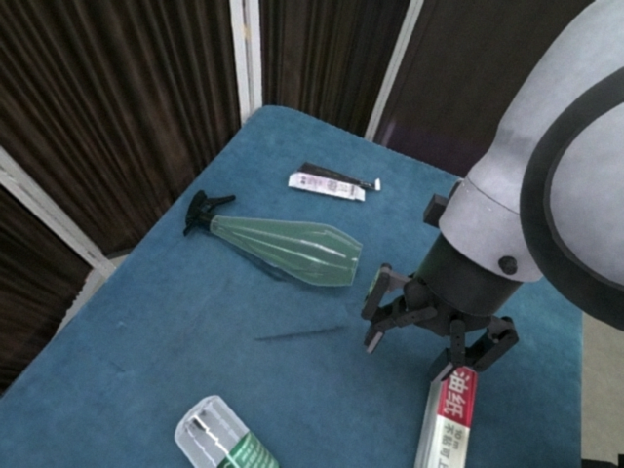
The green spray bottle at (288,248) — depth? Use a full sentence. Relative to the camera, the green spray bottle at (288,248) sits at a depth of 447 mm.
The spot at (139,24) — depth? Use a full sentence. Relative to the camera, the spot at (139,24) sits at a depth of 509 mm.
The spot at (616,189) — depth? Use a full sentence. Relative to the camera, the spot at (616,189) sits at a depth of 100 mm.
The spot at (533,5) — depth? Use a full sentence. Relative to the camera, the spot at (533,5) sits at a depth of 745 mm.
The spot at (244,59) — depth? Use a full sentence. Relative to the camera, the spot at (244,59) sits at a depth of 619 mm.
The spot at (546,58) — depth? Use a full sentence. Relative to the camera, the spot at (546,58) sits at a depth of 201 mm.
